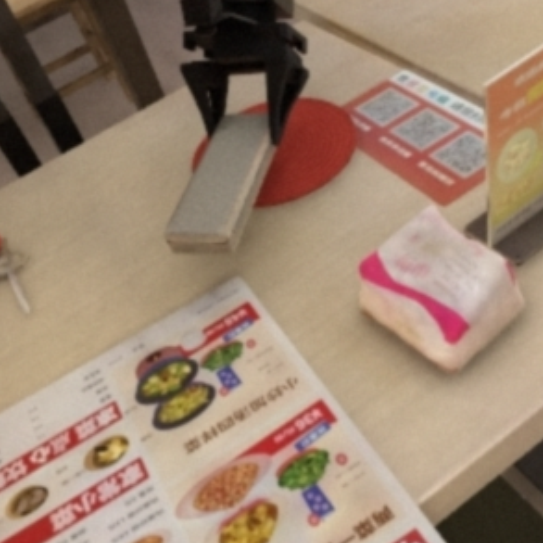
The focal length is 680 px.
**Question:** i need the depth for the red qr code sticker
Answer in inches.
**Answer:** around 27.4 in

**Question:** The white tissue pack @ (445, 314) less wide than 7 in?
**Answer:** yes

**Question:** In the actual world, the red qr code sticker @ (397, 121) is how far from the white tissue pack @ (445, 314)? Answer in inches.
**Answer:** around 11.8 in

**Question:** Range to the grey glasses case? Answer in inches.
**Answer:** around 23.6 in

